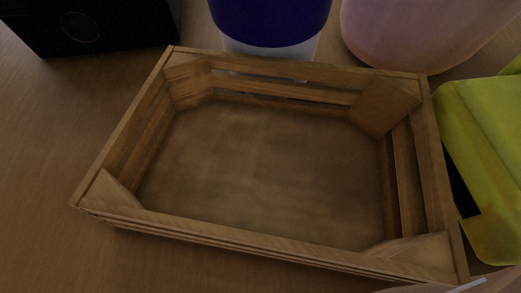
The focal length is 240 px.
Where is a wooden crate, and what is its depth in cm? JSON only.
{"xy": [198, 184], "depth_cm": 16.1}
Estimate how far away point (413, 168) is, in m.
0.133
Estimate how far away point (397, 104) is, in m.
0.144
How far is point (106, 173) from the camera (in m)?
0.116
